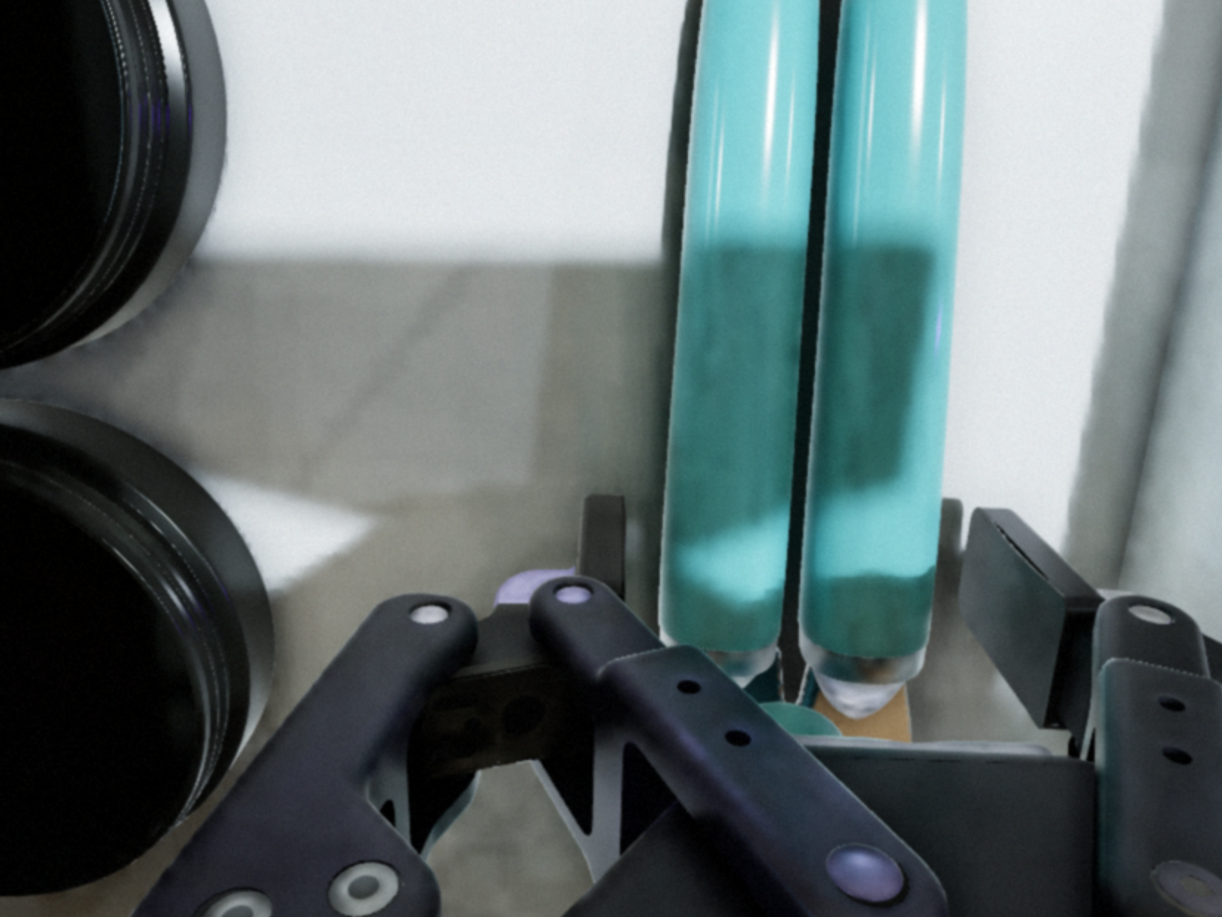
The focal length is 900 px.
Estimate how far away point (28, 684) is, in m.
0.19
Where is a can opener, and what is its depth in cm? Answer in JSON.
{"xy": [882, 525], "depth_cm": 14.9}
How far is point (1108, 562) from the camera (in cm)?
17.8
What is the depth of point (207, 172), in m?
0.15
